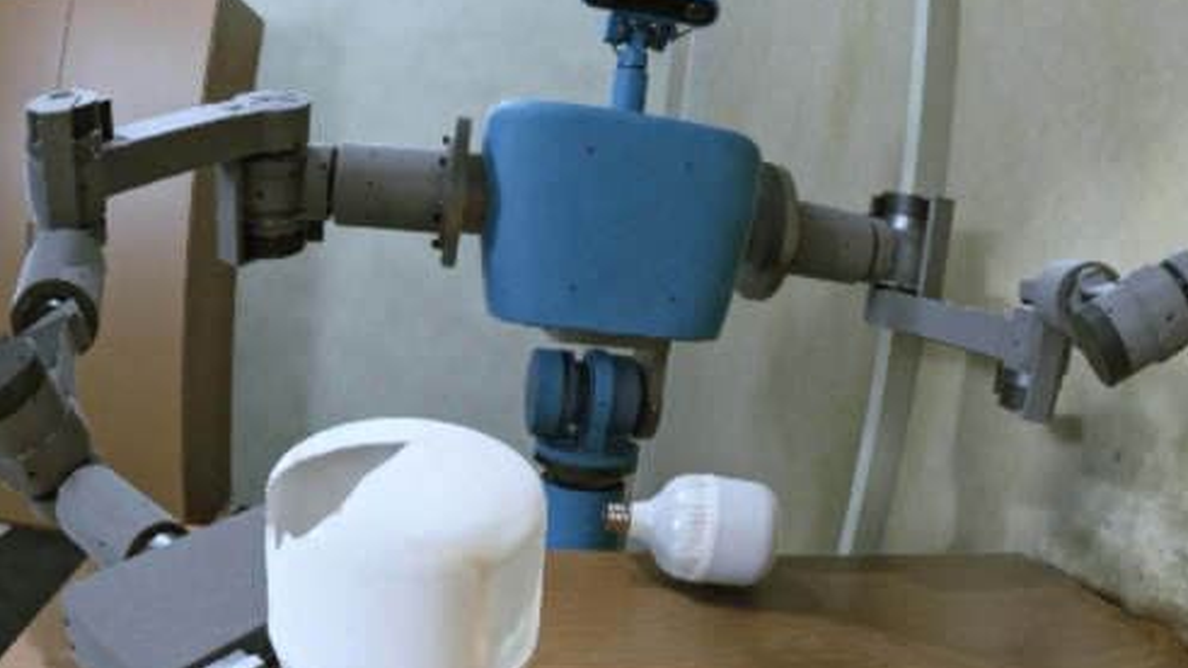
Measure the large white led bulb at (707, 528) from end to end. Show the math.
Real span ≈ 15.5 cm
Edges: (602, 520), (781, 535)
Span in the image = √((781 − 602)² + (535 − 520)²) = 180 px
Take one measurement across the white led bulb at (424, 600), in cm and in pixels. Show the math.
Real span ≈ 8.7 cm
Edges: (268, 600), (538, 600)
Span in the image = 538 − 268 = 270 px
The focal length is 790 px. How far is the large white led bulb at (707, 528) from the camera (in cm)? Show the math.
Depth = focal length × real span / span in the image = 790 × 15.5 / 180 = 68.0 cm
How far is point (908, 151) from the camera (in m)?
1.07
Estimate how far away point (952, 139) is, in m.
1.04
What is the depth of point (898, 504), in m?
1.15
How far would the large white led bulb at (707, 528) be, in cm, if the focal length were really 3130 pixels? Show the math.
Depth = focal length × real span / span in the image = 3130 × 15.5 / 180 = 269.5 cm
